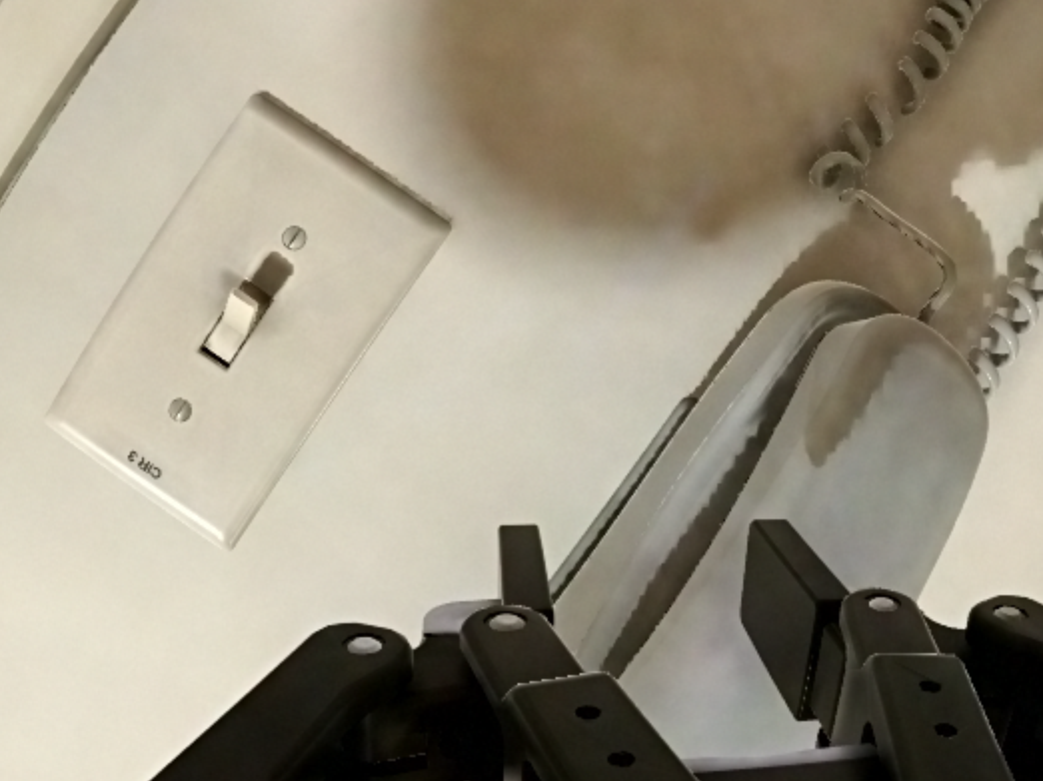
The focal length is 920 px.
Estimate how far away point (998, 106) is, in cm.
26.3
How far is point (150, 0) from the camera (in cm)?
24.5
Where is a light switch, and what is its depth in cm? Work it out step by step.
Position in the image: (256, 202)
Opposite edges: (129, 485), (355, 156)
Size in pixels = √((355 - 129)² + (485 - 156)²) = 399 px
Physical size ≈ 11.5 cm
Depth = focal length · physical size / size in pixels = 920 · 11.5 / 399 = 26.5 cm
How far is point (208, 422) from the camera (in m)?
0.26
